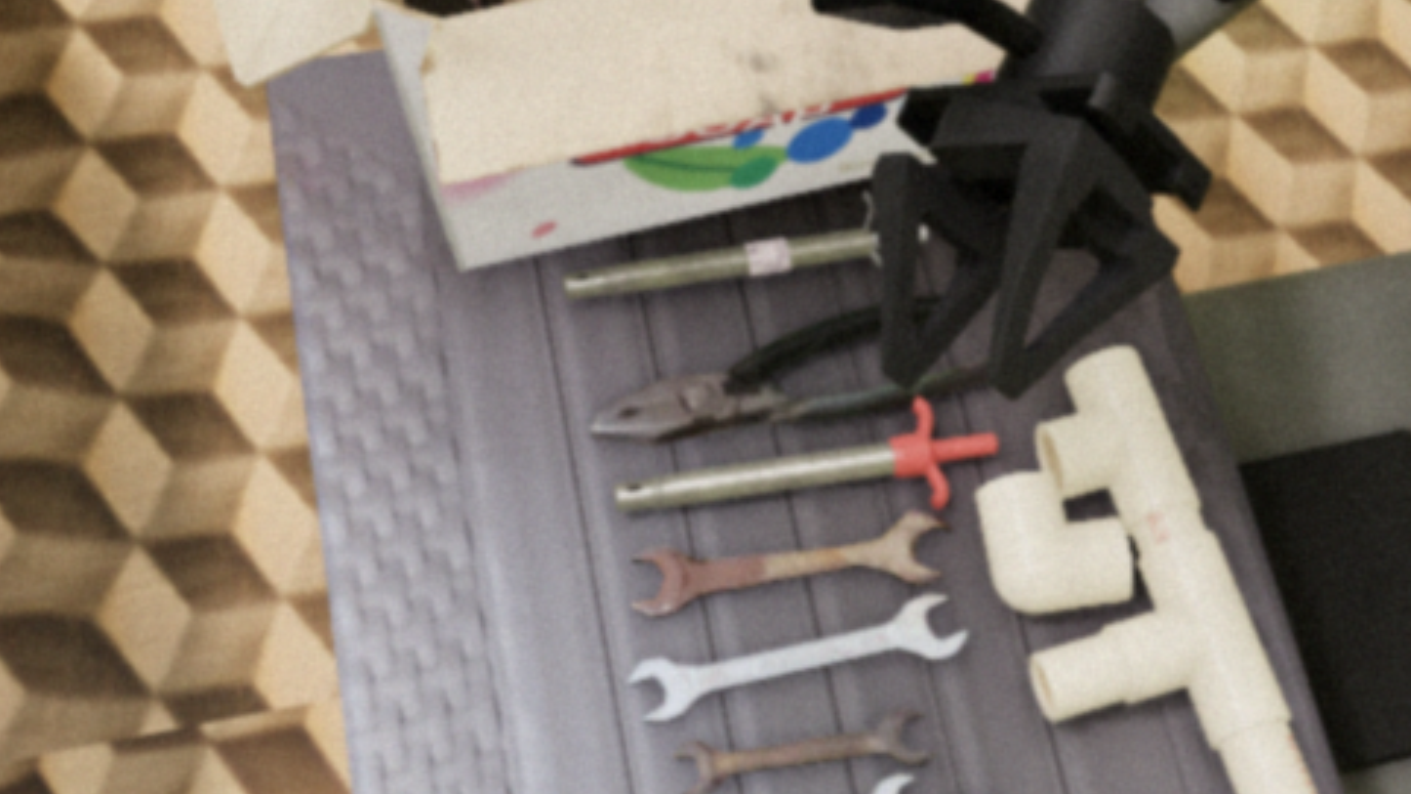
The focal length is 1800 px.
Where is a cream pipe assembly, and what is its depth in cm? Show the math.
Pixel: (1266, 780)
Edge pixels: (1036, 696), (1247, 607)
Size in the image = √((1247 - 1036)² + (696 - 607)²) = 229 px
Actual size ≈ 10.3 cm
Distance = focal length × actual size / size in the image = 1800 × 10.3 / 229 = 81.0 cm
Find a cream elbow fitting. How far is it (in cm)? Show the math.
Pixel: (1067, 558)
Edge pixels: (986, 553), (1124, 526)
Size in the image = √((1124 - 986)² + (553 - 526)²) = 141 px
Actual size ≈ 6.4 cm
Distance = focal length × actual size / size in the image = 1800 × 6.4 / 141 = 81.7 cm
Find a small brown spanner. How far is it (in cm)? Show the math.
Pixel: (856, 742)
Edge pixels: (696, 767), (901, 739)
Size in the image = √((901 - 696)² + (767 - 739)²) = 207 px
Actual size ≈ 9.0 cm
Distance = focal length × actual size / size in the image = 1800 × 9.0 / 207 = 78.3 cm
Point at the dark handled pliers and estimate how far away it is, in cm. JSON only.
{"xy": [724, 399], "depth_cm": 85.0}
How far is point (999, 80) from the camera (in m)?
0.616
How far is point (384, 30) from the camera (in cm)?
68.6
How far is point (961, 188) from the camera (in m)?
0.645
